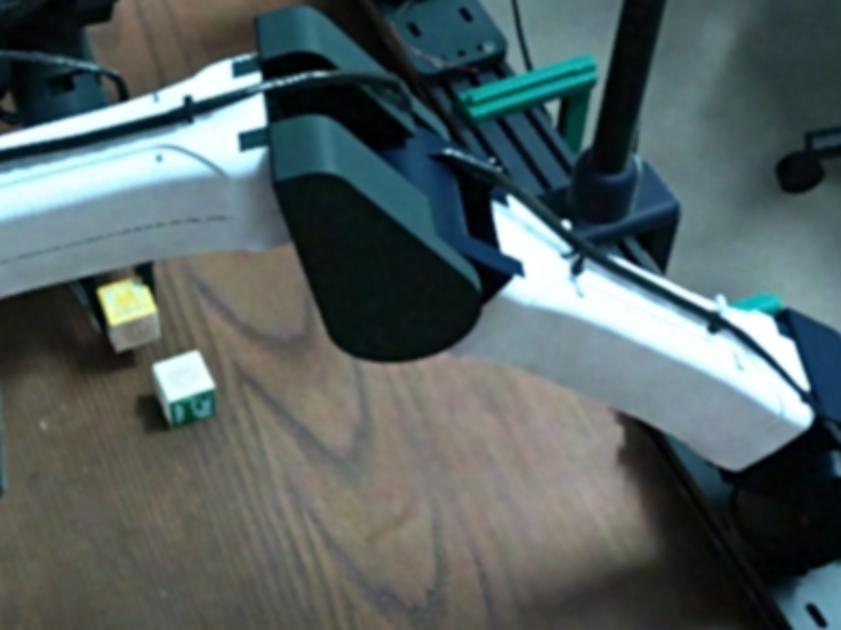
How wide is the block at (127, 315) from the gripper's point of view? Measure in cm. Round it. Digits only.
3
i need the depth for the block at (127, 315)
Measure in cm. Round it. Digits only.
96
